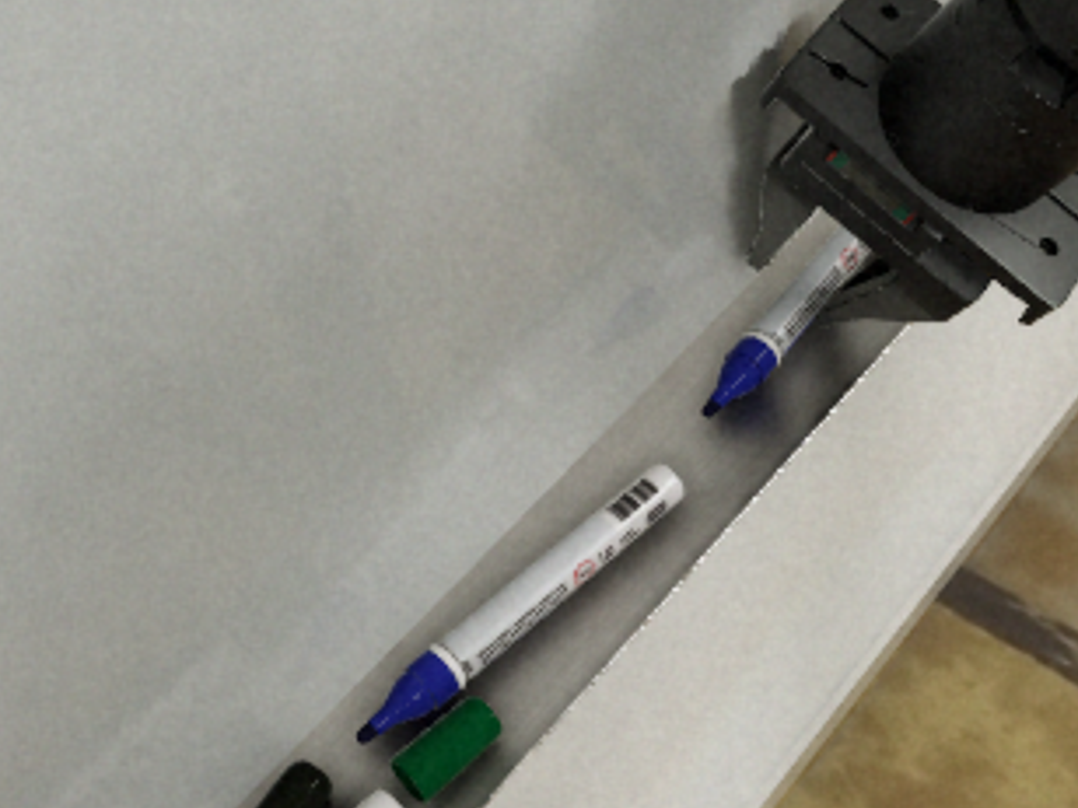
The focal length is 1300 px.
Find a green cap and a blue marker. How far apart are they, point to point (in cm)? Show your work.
Green cap: at (460, 729), depth ~ 37.2 cm
Blue marker: at (796, 299), depth ~ 45.4 cm
Difference across the image ~ 17.8 cm
Depth difference = 45.4 - 37.2 = 8.2 cm
Straight-line distance = sqrt(difference across the image**2 + depth difference**2) = sqrt(17.8**2 + 8.2**2) = 19.6 cm
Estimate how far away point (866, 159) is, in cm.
35.9
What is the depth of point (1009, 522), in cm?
133.6
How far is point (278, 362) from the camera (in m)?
0.290
